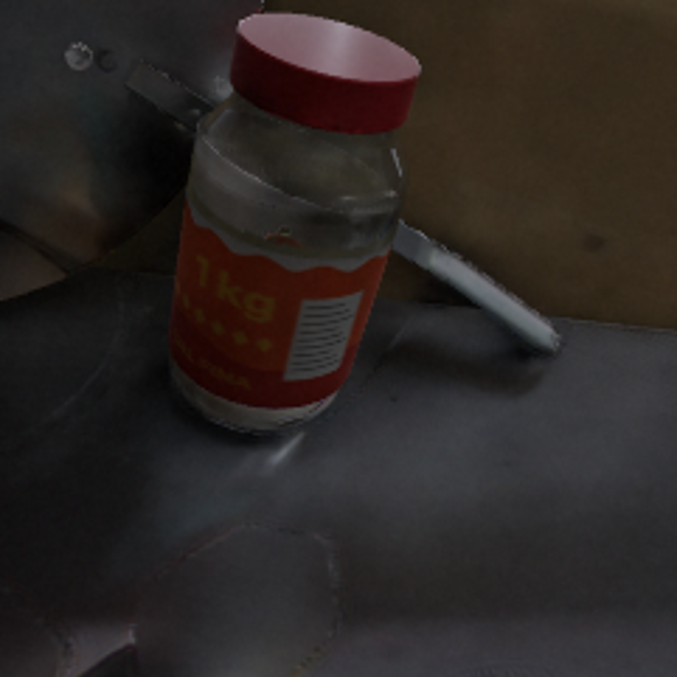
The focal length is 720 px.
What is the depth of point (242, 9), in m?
0.335
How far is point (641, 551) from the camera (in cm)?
34.7
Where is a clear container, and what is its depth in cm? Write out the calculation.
Pixel: (251, 285)
Endpoints: (180, 245), (375, 293)
Span in pixels = √((375 - 180)² + (293 - 245)²) = 201 px
Real span ≈ 8.8 cm
Distance = focal length · real span / span in pixels = 720 · 8.8 / 201 = 31.5 cm
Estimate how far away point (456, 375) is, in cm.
42.4
